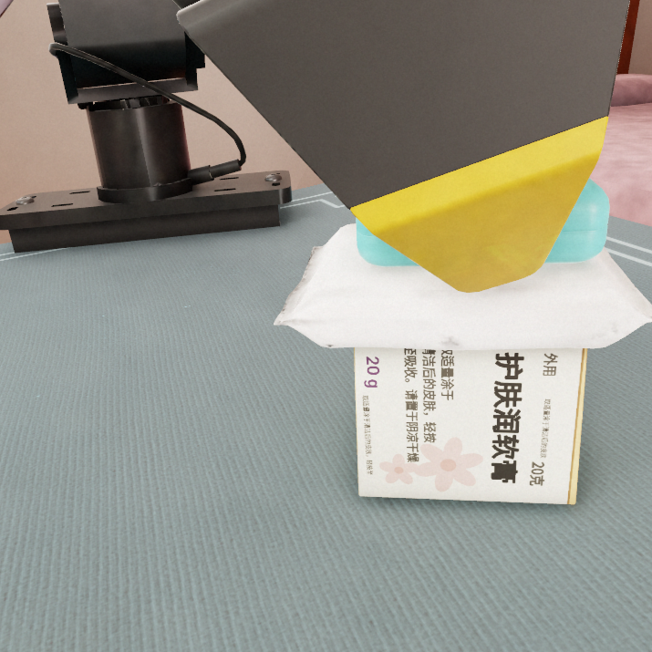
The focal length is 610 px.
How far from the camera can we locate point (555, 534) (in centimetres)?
14.6

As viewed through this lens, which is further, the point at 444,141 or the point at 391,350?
the point at 391,350

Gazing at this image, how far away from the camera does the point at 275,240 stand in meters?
0.38

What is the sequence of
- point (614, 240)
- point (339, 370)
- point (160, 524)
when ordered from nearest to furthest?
point (160, 524) → point (339, 370) → point (614, 240)

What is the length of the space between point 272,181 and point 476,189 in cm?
34.9

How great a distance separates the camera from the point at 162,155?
39.1 centimetres

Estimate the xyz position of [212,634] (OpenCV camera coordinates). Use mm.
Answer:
(-23, 63, 128)

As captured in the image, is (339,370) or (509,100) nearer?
(509,100)

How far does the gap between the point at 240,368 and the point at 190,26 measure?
0.16m

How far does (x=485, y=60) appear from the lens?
0.08 meters

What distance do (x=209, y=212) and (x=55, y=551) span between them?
0.28m

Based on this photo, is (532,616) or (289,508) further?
(289,508)

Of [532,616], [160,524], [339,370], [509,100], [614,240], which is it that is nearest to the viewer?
[509,100]

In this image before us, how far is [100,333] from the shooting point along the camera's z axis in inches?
10.62

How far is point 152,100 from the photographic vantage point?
0.38 metres

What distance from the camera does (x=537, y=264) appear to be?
0.364ft

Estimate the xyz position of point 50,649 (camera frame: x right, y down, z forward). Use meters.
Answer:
(-0.057, 0.067, 0.127)

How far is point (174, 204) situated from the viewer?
0.40 meters

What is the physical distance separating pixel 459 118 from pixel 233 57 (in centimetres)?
3.1

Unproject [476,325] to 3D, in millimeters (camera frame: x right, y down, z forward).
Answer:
(31, 0, 128)

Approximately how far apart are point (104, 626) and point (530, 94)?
0.13m

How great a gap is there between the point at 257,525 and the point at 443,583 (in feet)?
0.15

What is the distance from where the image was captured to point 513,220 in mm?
95
